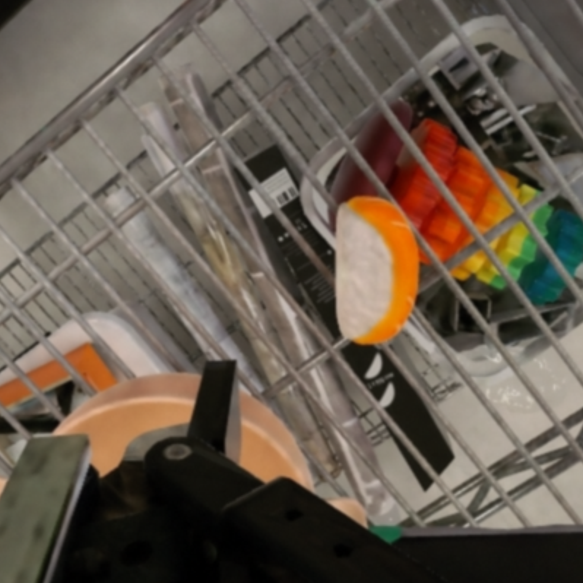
The spot at (558,190) lies roughly 0.15 metres from the fingertips.
In the pointing direction, the distance still to close between the jaws and the spot at (420,155) is 0.12 metres.
With respect to the fingers, the spot at (95,425) is located on the left.
The planar move that aligns the end effector with the spot at (420,155) is 0.02 metres to the right and 0.04 metres up.
The camera sees the spot at (95,425) at a depth of 0.29 metres.
